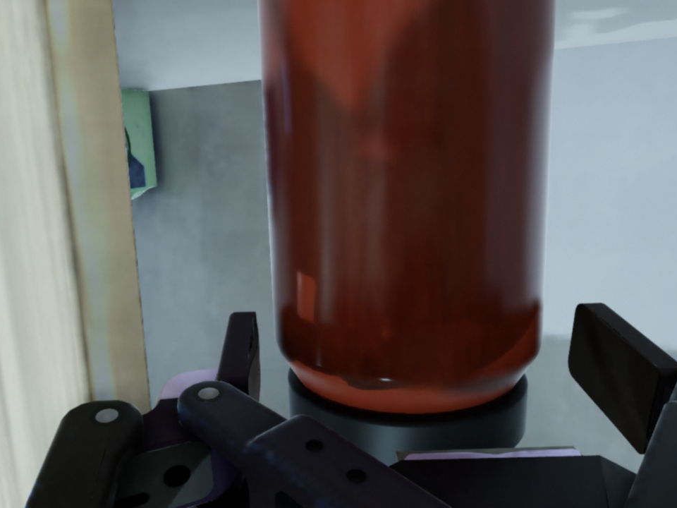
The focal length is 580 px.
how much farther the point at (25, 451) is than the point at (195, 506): 2.1 cm
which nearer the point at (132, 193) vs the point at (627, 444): The point at (627, 444)
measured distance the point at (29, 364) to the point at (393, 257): 8.5 cm
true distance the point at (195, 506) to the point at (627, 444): 32.7 cm
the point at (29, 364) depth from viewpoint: 12.7 cm
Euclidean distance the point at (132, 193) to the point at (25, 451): 35.1 cm
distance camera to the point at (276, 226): 14.3 cm
